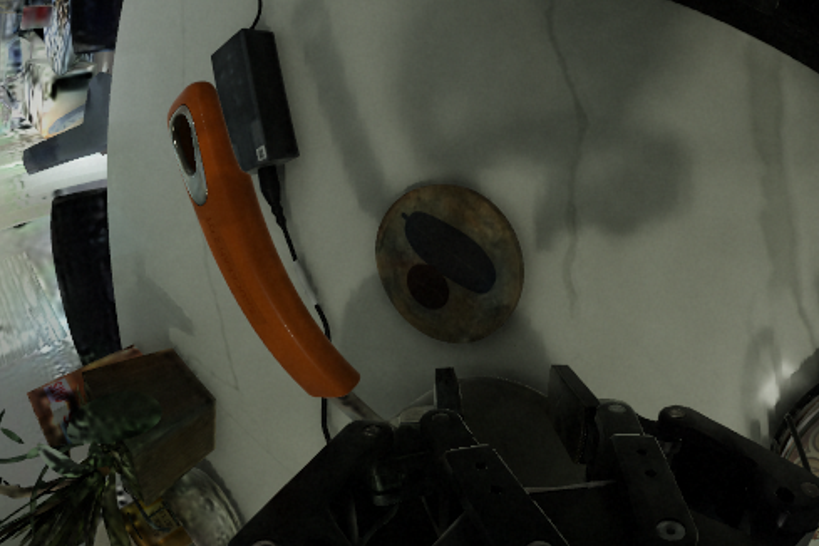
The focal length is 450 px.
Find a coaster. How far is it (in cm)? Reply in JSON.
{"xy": [432, 247], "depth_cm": 26.5}
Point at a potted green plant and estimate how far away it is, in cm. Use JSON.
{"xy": [158, 389], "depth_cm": 48.9}
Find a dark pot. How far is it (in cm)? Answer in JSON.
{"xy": [315, 362], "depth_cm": 16.8}
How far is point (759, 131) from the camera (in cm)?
15.3
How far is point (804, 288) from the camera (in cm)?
16.3
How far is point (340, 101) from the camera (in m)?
0.273
